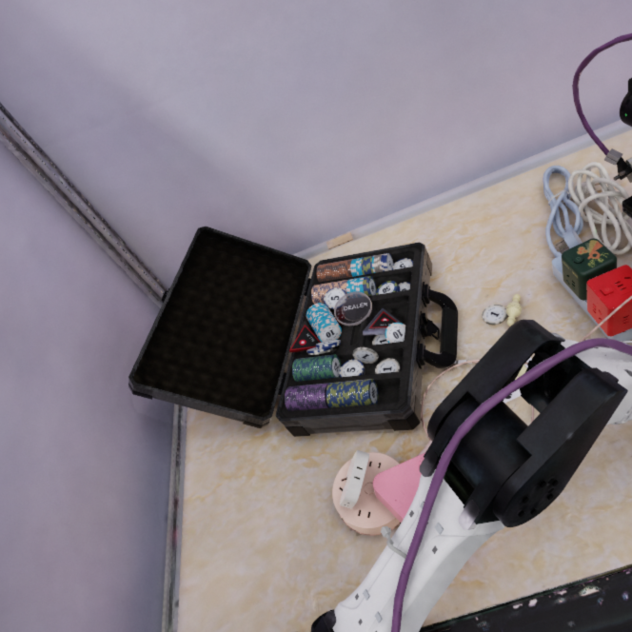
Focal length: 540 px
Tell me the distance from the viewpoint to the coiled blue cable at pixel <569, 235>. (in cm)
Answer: about 83.0 cm
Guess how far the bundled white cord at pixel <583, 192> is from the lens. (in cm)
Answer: about 88.5 cm
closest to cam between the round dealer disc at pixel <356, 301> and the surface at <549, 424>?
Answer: the surface at <549, 424>
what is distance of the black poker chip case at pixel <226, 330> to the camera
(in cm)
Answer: about 88.4 cm
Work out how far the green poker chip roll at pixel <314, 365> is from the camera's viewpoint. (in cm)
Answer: about 82.4 cm
